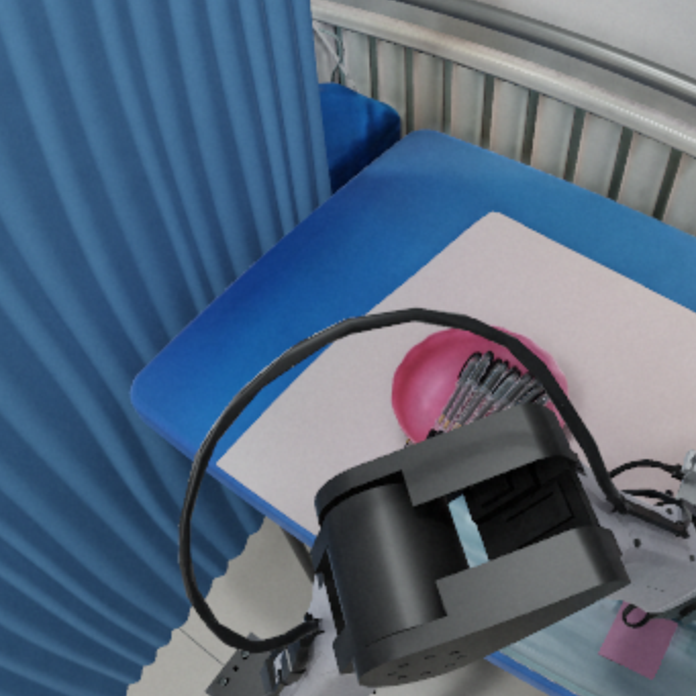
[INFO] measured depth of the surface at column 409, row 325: 880 millimetres
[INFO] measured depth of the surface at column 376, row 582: 268 millimetres
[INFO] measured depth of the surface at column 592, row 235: 956 millimetres
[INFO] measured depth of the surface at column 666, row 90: 834 millimetres
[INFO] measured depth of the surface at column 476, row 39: 1082 millimetres
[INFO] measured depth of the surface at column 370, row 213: 1033 millimetres
